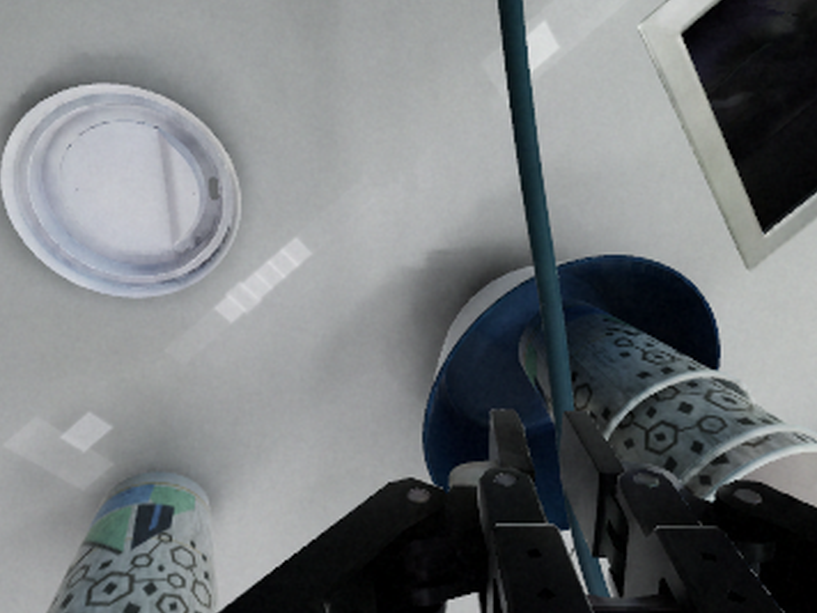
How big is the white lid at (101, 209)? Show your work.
Actual span: about 9.3 cm
Edges: (46, 265), (194, 117)
Apparent span = sqrt((194 - 46)^2 + (265 - 117)^2) = 209 px
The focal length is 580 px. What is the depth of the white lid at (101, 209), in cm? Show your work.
Depth = focal length * actual span / apparent span = 580 * 9.3 / 209 = 25.8 cm
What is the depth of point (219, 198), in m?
0.28
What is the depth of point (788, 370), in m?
0.45
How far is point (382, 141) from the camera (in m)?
0.29
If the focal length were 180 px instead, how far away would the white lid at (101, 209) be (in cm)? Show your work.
Depth = focal length * actual span / apparent span = 180 * 9.3 / 209 = 8.0 cm
